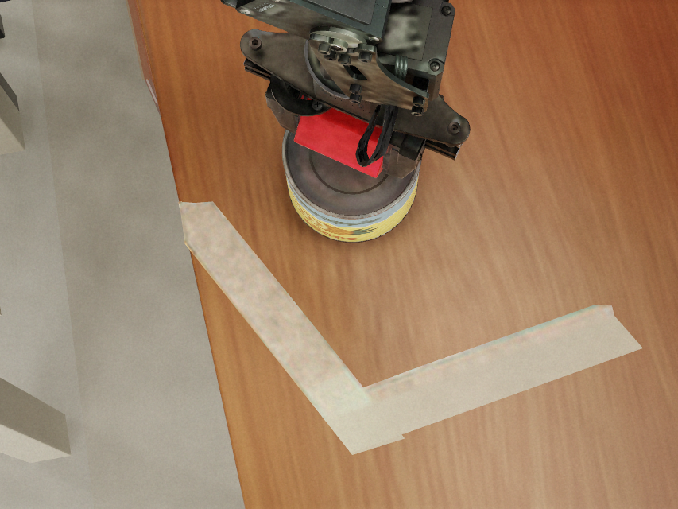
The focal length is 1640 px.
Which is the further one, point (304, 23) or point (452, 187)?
point (452, 187)

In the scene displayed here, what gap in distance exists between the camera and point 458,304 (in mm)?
812

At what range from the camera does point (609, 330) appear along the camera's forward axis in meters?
0.808

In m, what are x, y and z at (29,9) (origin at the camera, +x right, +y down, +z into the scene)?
(-0.308, -0.243, 1.630)

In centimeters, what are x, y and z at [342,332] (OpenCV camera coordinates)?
(0.2, 3.9, 81.0)

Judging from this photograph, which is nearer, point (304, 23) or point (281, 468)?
point (304, 23)

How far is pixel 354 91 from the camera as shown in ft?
1.993

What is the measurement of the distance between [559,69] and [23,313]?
857 millimetres

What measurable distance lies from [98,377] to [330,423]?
2.588 ft

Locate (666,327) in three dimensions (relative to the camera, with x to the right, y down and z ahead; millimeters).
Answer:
(162, 36, 809)

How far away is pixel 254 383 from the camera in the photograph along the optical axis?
805 millimetres

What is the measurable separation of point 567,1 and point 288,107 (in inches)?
8.55

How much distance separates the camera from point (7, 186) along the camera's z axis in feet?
5.231

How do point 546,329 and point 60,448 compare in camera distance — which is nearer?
point 546,329

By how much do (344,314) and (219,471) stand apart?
75.6 cm

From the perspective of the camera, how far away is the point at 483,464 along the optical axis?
0.797 meters

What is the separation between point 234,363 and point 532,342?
148mm

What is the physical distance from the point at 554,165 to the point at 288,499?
0.213 metres

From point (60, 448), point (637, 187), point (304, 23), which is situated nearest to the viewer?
point (304, 23)

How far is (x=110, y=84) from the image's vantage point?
161.3 centimetres

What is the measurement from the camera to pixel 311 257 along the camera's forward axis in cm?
81.8

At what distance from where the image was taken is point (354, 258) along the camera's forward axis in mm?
817

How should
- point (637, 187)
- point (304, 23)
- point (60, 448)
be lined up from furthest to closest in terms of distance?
point (60, 448), point (637, 187), point (304, 23)
